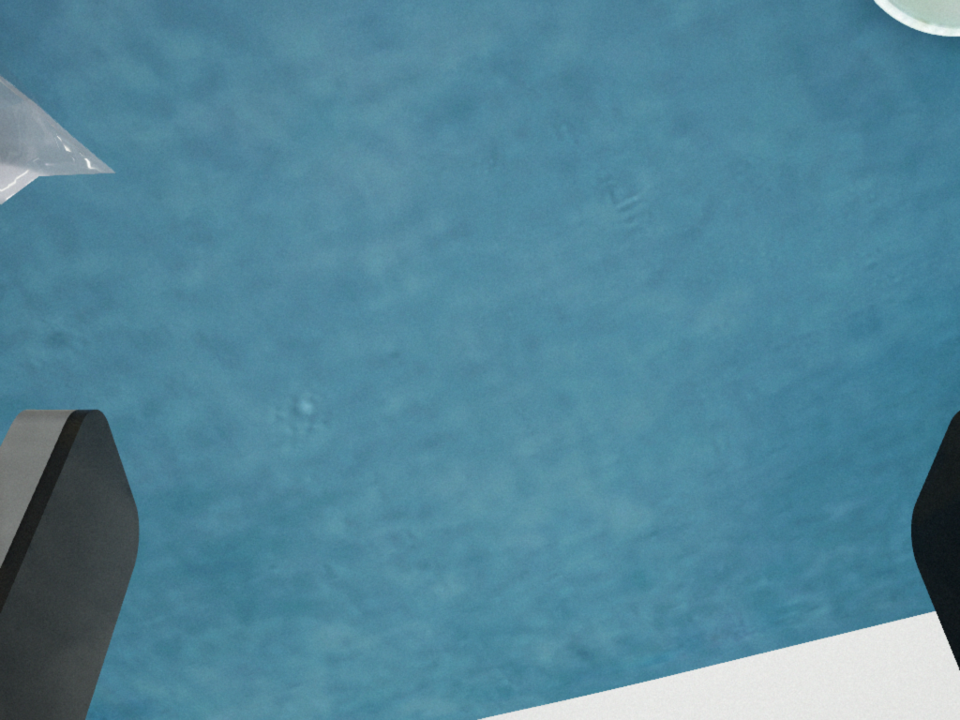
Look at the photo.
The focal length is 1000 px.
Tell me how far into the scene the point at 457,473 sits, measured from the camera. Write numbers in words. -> Four hundred twenty-four millimetres.
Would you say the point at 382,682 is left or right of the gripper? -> Left.
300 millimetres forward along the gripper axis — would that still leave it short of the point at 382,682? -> No.
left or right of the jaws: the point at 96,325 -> Left.
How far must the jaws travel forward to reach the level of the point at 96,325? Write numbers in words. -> Two hundred nine millimetres.
